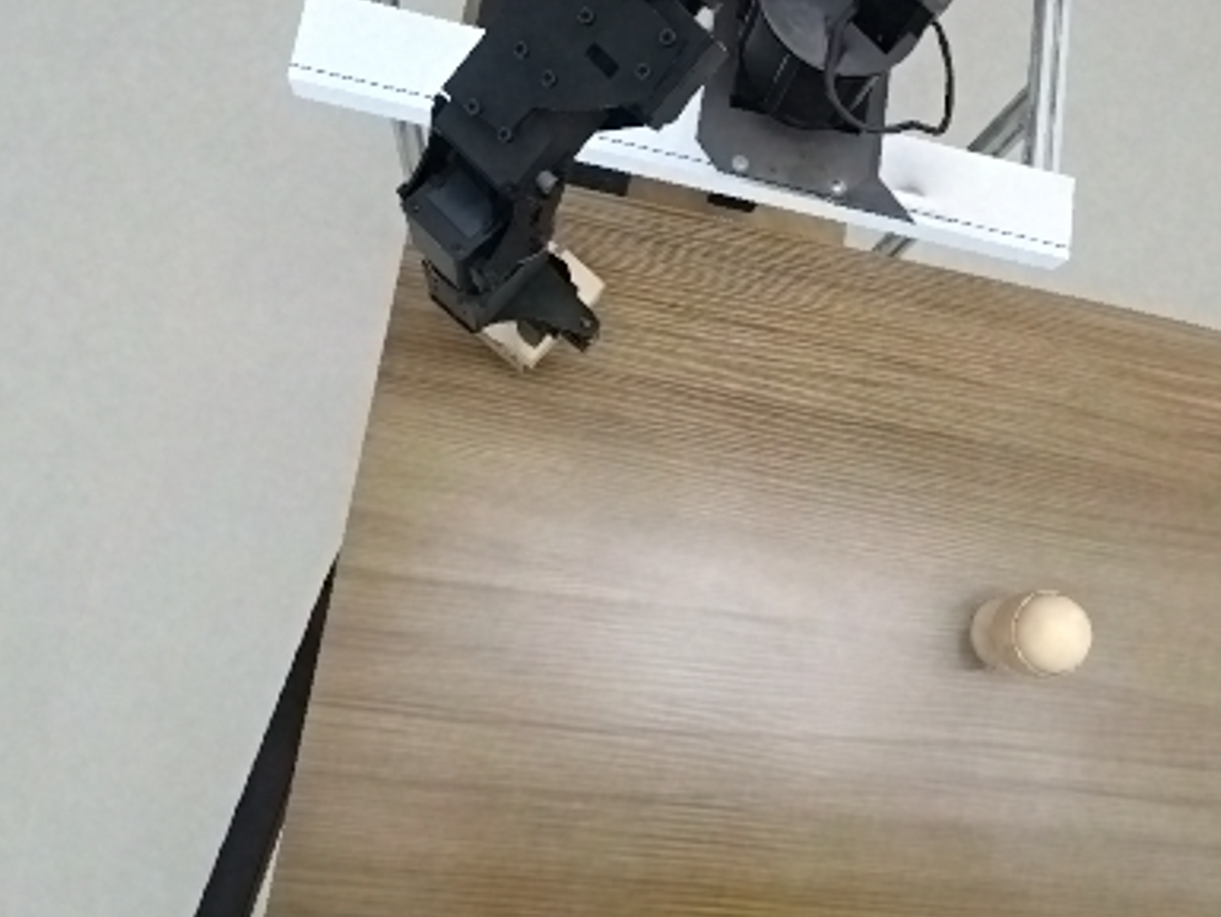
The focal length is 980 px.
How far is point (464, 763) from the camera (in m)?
0.509
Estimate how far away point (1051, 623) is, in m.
0.513
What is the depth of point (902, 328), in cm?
60.7
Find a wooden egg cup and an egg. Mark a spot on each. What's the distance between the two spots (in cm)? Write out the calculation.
Wooden egg cup: at (1003, 639), depth ~ 53.4 cm
Egg: at (1057, 645), depth ~ 51.1 cm
Offset across the image ~ 2.2 cm
Depth offset = 53.4 - 51.1 = 2.3 cm
Distance = sqrt(offset across the image**2 + depth offset**2) = sqrt(2.2**2 + 2.3**2) = 3.2 cm
